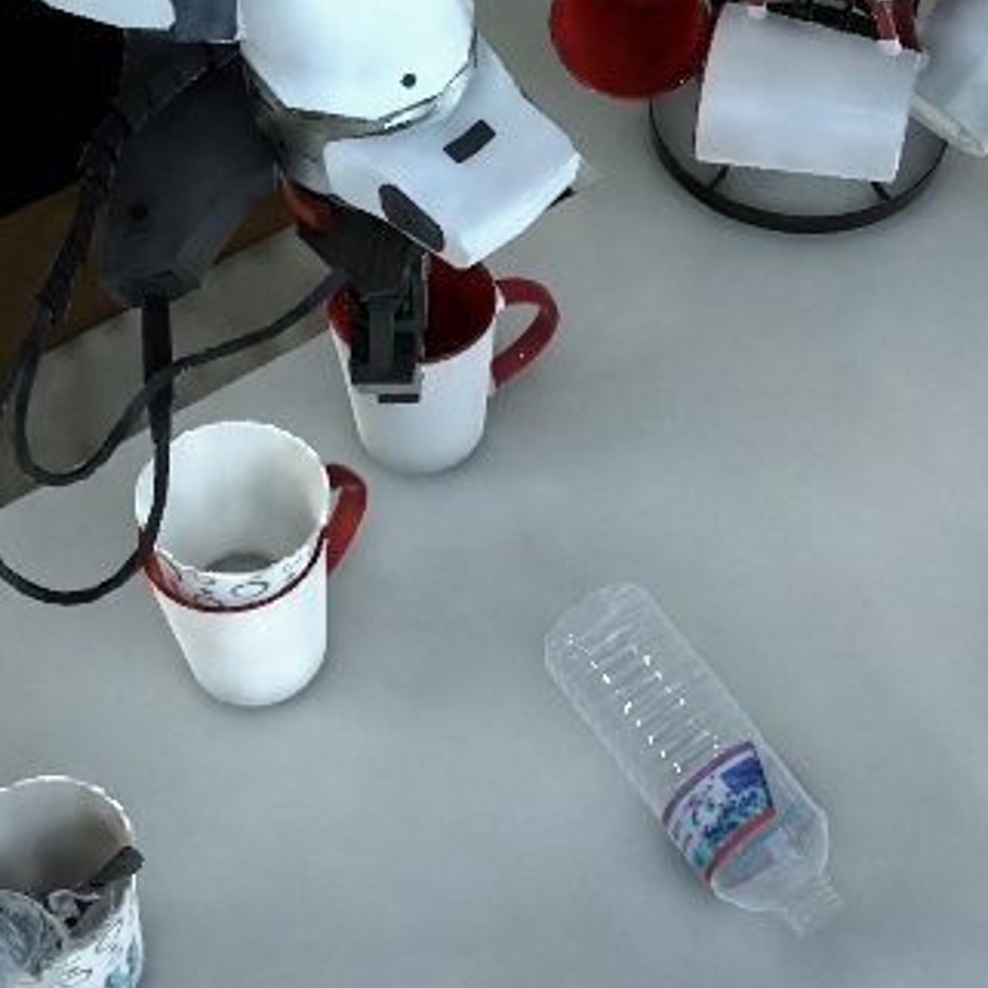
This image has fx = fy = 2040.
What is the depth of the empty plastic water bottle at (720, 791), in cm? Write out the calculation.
Real size ≈ 19.4 cm
Opposite edges: (576, 606), (824, 925)
Apparent size = √((824 − 576)² + (925 − 606)²) = 404 px
Depth = focal length × real size / apparent size = 2040 × 19.4 / 404 = 98.0 cm
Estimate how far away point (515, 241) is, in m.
1.24
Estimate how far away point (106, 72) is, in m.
2.18
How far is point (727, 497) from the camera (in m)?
1.13
